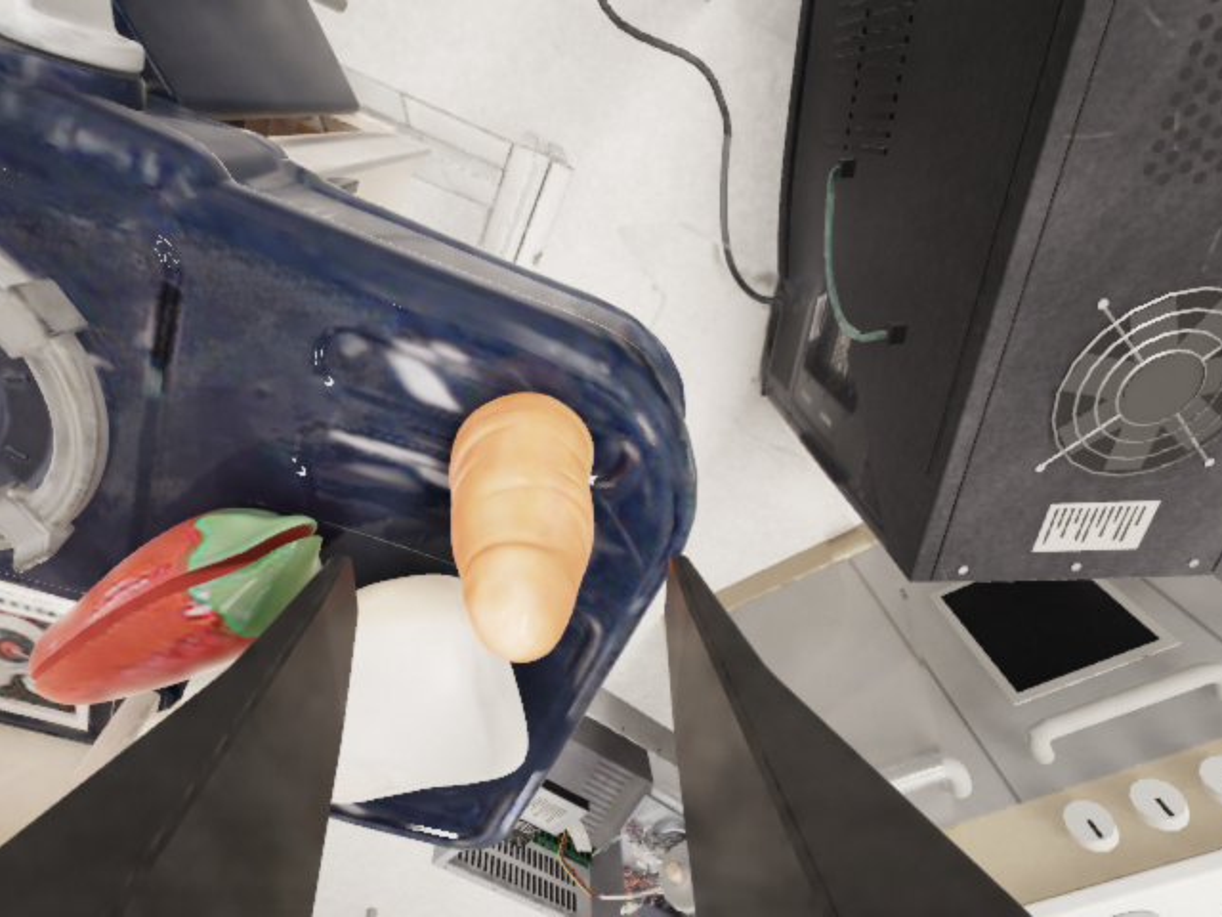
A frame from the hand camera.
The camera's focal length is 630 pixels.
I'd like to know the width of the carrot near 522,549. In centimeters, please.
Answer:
about 2.5 cm
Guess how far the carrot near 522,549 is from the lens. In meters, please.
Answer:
about 0.096 m
